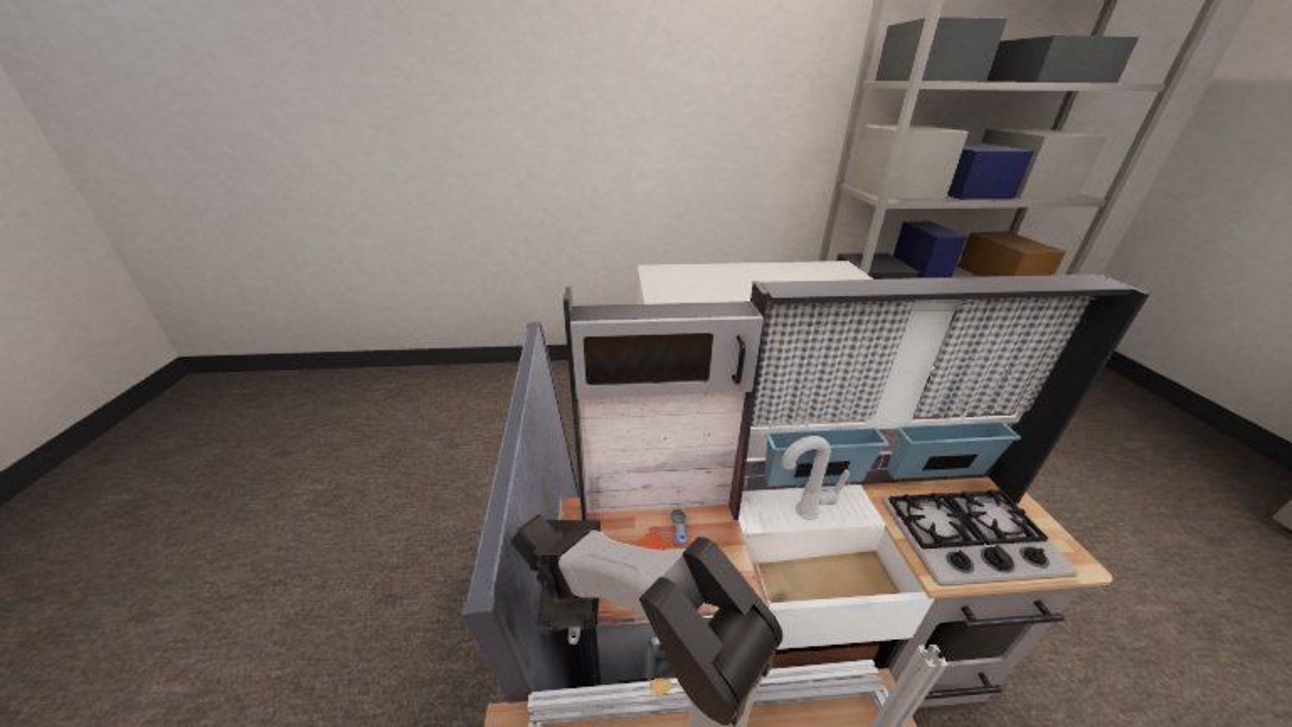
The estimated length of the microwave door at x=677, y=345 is 32.4 cm.
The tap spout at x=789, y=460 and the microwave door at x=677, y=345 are 35.4 cm apart.
